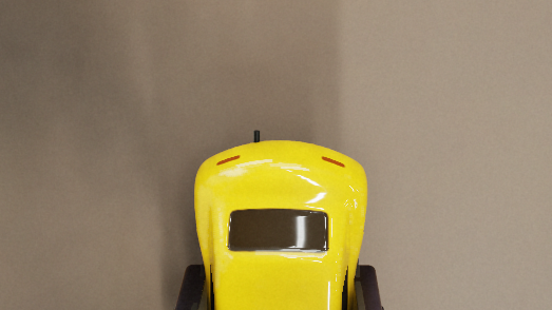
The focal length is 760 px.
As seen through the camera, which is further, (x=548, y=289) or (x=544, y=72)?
(x=548, y=289)

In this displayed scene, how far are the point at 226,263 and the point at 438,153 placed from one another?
9.6cm

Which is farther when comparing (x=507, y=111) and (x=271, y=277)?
(x=507, y=111)

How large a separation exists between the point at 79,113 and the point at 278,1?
0.245 feet

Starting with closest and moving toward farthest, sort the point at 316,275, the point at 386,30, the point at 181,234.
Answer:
1. the point at 316,275
2. the point at 386,30
3. the point at 181,234

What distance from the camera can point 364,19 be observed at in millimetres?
240

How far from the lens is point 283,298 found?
191mm

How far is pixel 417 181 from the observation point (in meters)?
0.26

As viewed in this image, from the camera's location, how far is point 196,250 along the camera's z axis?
264mm

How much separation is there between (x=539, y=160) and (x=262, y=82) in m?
0.10

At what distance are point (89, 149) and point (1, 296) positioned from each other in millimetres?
64

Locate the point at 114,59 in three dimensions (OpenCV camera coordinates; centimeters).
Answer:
(-5.2, -3.1, 24.4)

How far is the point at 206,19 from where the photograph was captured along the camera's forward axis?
0.24 metres

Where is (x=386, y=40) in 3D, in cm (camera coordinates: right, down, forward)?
(3.6, -3.7, 24.2)

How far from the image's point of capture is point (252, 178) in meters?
0.20

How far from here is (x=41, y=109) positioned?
0.25 m

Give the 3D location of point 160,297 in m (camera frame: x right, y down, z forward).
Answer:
(-0.041, 0.051, 0.270)

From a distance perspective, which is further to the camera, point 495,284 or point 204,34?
point 495,284

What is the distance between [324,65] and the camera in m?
0.24

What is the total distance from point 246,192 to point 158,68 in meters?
0.07

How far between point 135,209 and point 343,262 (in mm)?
93

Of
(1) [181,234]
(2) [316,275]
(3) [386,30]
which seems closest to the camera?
(2) [316,275]

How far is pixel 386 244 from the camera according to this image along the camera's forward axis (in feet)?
0.86
